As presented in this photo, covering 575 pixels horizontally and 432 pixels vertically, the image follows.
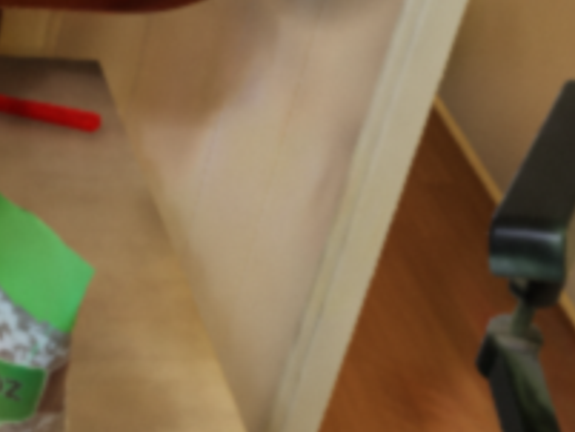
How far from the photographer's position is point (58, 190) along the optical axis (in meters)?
1.382

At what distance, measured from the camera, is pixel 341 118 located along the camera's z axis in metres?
1.761

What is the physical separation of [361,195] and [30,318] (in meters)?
0.860

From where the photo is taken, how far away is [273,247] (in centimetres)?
183.6

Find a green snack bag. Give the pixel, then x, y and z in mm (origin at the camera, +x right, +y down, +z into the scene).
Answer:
(24, 316), at (-143, 54, 976)

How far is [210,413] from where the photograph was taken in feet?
3.985

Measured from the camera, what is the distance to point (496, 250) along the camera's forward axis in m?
0.769

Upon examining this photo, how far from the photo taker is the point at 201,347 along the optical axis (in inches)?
49.97

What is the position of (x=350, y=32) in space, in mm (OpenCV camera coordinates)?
(59, -171, 1700)

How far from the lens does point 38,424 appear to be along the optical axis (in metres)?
1.018

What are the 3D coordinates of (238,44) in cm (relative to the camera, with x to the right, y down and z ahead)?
(-4.5, -15.8, 167.1)

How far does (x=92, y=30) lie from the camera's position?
1611 millimetres
